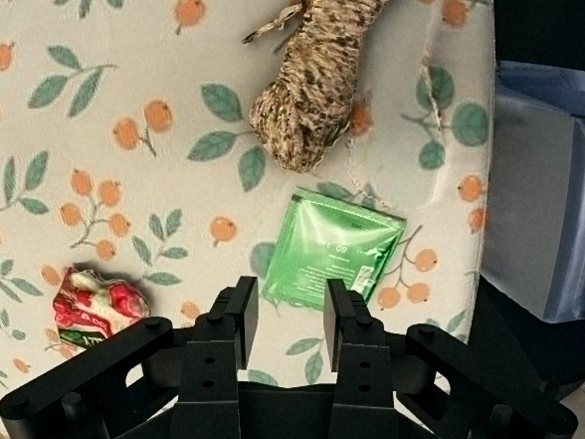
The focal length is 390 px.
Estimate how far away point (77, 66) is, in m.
0.233
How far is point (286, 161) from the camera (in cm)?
24.7
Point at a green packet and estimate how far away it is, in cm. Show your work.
Position in the image: (367, 245)
Endpoints: (277, 241), (382, 274)
Size in the image = sqrt((382 - 277)^2 + (274 - 241)^2) = 110 px
Physical size ≈ 8.9 cm
Depth = focal length * physical size / size in the image = 390 * 8.9 / 110 = 31.6 cm
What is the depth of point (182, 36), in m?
0.229
